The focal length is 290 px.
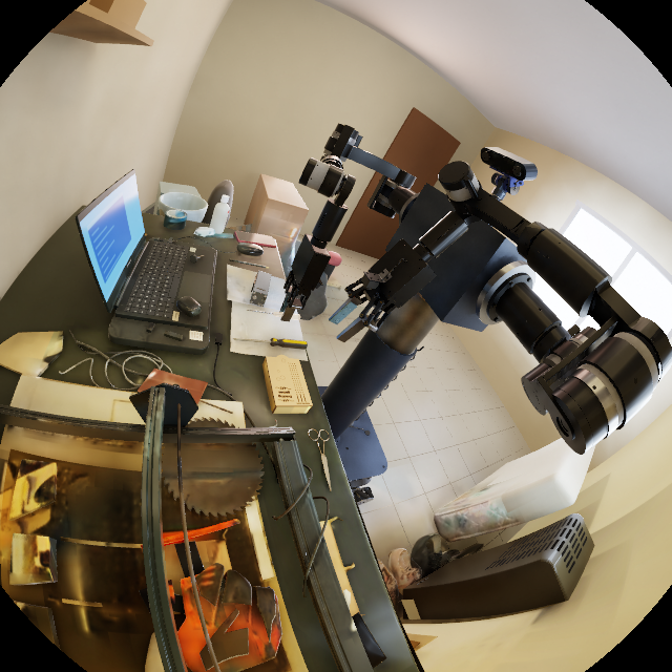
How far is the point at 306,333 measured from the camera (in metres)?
2.056

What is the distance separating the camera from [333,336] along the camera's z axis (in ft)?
7.139

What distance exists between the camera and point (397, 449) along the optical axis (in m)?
1.636

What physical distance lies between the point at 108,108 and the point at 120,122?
20.7 centimetres

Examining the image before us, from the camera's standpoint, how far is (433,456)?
67.63 inches

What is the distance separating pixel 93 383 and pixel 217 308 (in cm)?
38.3

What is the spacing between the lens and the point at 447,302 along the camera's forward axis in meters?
0.580

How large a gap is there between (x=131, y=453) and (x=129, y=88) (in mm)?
1443

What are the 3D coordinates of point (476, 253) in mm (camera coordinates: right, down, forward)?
(285, -168, 523)

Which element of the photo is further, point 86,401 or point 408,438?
point 408,438

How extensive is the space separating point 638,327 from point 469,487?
189.1 centimetres

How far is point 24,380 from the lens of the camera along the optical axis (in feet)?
0.984

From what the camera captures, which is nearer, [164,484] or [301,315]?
[164,484]

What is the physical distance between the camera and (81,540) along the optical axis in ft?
0.697

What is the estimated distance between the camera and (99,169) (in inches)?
31.18

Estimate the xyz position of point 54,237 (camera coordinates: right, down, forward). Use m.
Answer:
(-0.900, -0.313, 0.564)

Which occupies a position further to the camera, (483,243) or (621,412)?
(483,243)
